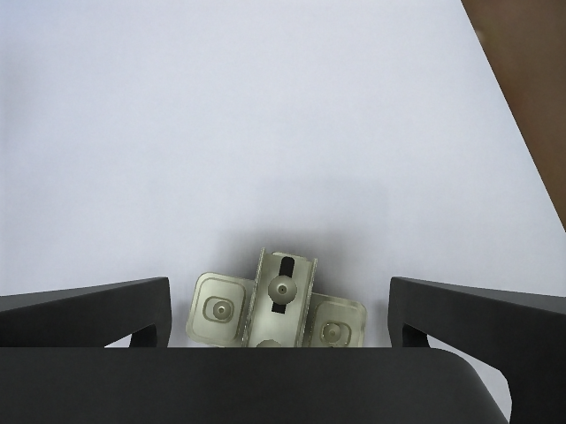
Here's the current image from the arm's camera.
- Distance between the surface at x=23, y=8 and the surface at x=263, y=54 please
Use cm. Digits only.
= 8.6
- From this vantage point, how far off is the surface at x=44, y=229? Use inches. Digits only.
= 6.0
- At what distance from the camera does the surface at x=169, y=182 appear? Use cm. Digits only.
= 15.5
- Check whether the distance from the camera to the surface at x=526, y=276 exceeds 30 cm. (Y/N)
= N.
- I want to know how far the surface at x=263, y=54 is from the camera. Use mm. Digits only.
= 164
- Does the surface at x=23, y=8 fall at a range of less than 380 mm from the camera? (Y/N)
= Y.
